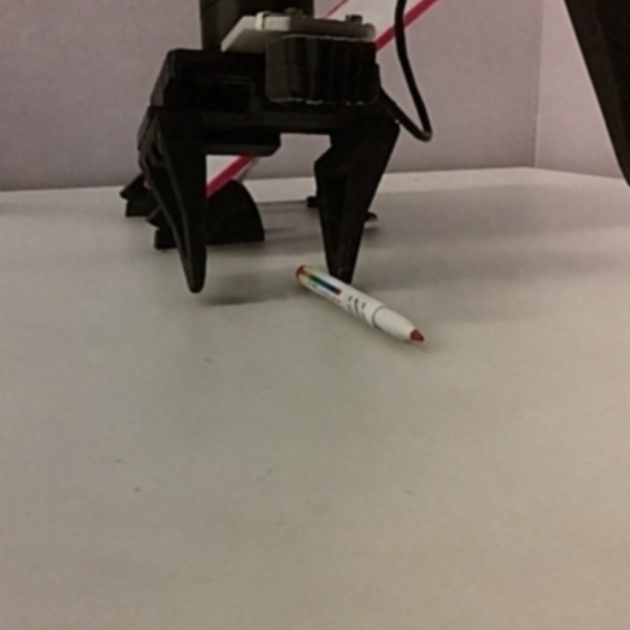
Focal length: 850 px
> What is the distance between the camera and the white marker @ (x=351, y=300)? In mm, please.
Approximately 367 millimetres.
> What is the distance between the camera and the point at (x=528, y=561)? In mm, please.
Approximately 173 millimetres.
> What is the distance between the camera and the point at (x=438, y=211)? In mm, please.
Approximately 710 millimetres.
